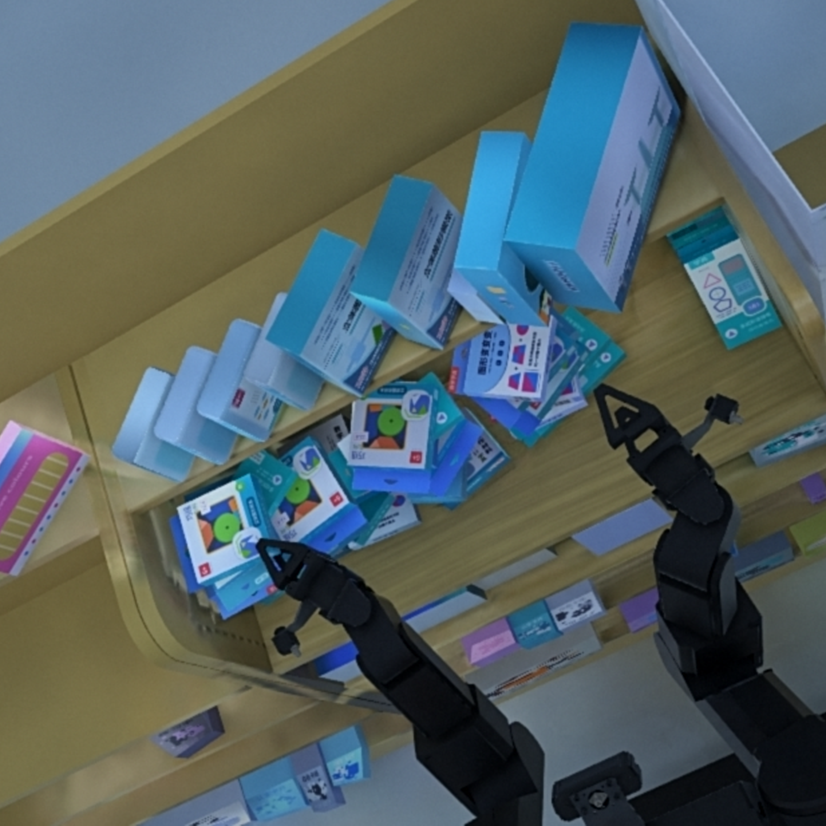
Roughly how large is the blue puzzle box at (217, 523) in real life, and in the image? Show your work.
Physical size ≈ 11.8 cm
Opposite edges: (205, 494), (239, 571)
Size in pixels = sqrt((239 - 205)^2 + (571 - 494)^2) = 84 px
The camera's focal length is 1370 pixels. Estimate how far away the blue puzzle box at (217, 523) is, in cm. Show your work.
Distance = focal length * physical size / size in pixels = 1370 * 11.8 / 84 = 192.5 cm
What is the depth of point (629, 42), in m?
1.540
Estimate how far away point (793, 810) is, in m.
1.329
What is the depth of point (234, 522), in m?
1.874
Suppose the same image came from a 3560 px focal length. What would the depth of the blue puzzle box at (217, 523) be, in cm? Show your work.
Distance = focal length * physical size / size in pixels = 3560 * 11.8 / 84 = 500.1 cm
